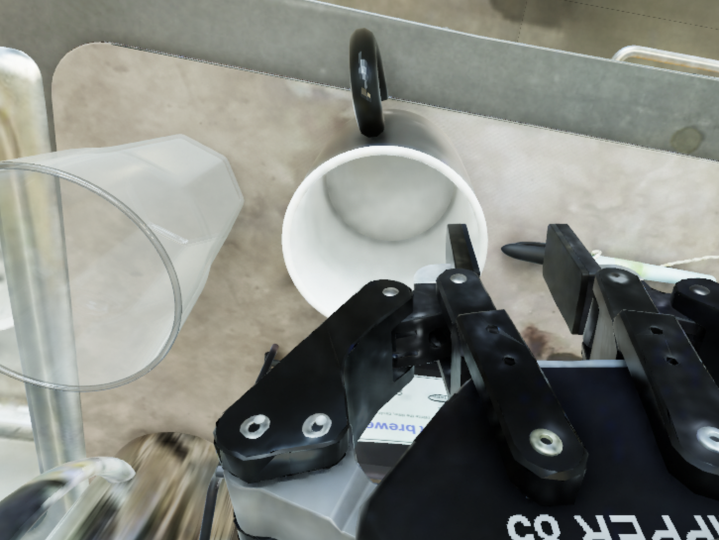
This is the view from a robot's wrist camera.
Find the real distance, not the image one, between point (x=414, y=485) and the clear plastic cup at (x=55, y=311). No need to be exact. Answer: 21 centimetres.
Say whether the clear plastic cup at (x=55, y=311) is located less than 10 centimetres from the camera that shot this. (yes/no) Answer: No.
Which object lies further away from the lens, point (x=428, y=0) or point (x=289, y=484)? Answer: Point (x=428, y=0).
